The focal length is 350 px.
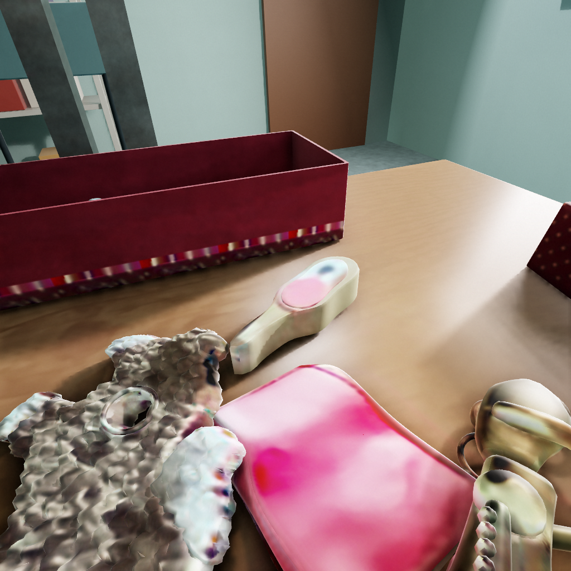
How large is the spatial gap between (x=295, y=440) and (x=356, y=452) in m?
0.013

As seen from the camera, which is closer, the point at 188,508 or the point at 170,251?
the point at 188,508

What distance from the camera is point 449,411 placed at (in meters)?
0.087

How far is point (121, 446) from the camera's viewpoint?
7.4cm

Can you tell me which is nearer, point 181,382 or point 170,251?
point 181,382

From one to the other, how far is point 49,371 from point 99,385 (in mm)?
25

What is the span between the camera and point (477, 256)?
0.144 meters

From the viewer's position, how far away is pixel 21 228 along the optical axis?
11.2 cm

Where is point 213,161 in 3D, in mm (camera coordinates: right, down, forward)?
(-38, -64, 182)

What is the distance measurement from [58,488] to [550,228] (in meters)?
0.163

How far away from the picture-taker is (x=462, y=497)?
0.060 metres

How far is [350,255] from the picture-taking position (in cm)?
14.8

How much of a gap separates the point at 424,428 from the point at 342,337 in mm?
35

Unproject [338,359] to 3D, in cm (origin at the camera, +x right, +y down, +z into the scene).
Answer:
(1.5, 2.2, 10.2)

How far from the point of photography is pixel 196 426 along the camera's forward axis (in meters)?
0.077

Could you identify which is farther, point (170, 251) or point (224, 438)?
point (170, 251)

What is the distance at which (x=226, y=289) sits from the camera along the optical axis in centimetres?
13.1
